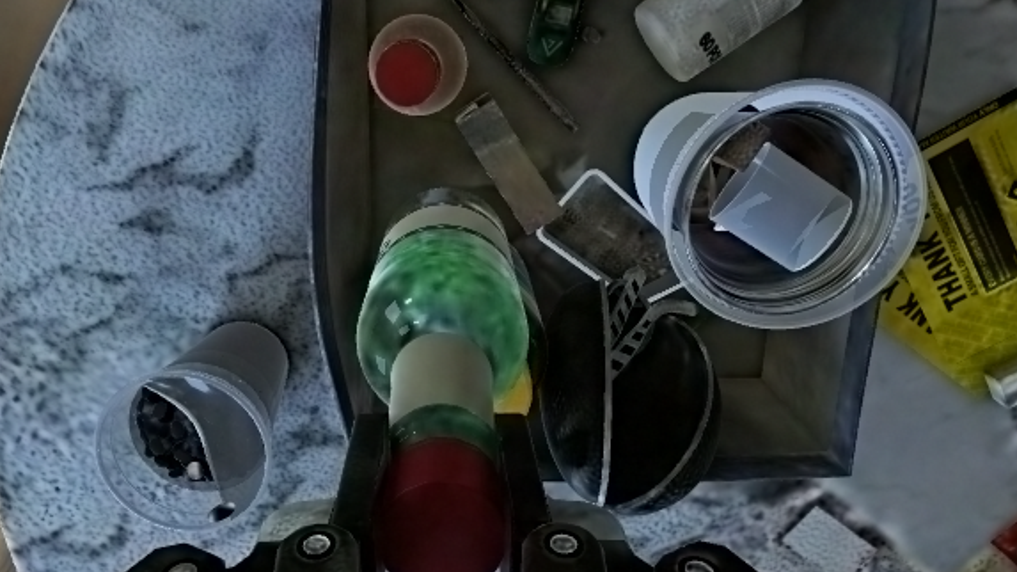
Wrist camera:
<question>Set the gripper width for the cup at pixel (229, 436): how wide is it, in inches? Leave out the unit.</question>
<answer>4.3</answer>
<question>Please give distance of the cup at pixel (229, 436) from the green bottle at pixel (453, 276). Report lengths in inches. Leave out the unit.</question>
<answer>9.9</answer>
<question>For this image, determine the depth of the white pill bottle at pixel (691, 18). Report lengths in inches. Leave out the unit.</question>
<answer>15.9</answer>
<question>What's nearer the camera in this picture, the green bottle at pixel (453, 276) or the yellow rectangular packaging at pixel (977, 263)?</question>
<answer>green bottle</answer>
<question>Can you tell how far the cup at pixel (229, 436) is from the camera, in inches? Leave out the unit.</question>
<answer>15.8</answer>
